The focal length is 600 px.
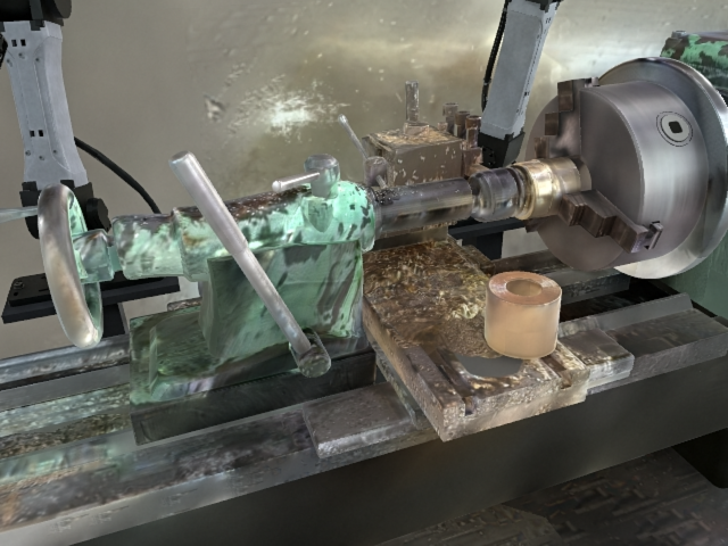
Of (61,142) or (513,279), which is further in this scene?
(61,142)

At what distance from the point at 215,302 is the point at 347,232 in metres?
0.11

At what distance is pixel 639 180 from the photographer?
0.48m

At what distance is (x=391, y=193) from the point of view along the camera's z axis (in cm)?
49.2

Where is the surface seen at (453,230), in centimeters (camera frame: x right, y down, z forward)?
(14.5, -6.9, 96.8)

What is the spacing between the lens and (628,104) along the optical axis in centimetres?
50.0

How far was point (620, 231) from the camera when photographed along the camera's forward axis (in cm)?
50.6

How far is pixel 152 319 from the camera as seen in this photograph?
1.734ft

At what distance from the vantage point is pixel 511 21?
832 millimetres

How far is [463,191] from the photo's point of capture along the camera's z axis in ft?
1.67

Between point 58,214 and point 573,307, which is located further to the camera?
point 573,307

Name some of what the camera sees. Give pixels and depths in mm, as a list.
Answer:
- carriage (460,373): 425 mm
- bushing (520,307): 420 mm

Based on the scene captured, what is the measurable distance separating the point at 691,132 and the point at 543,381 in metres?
0.26

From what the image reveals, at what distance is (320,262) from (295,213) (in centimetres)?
4.2

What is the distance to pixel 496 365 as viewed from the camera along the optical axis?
0.43 m

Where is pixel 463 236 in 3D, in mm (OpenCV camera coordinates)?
(161, -60, 964)

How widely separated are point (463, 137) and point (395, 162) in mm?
88

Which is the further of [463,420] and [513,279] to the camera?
[513,279]
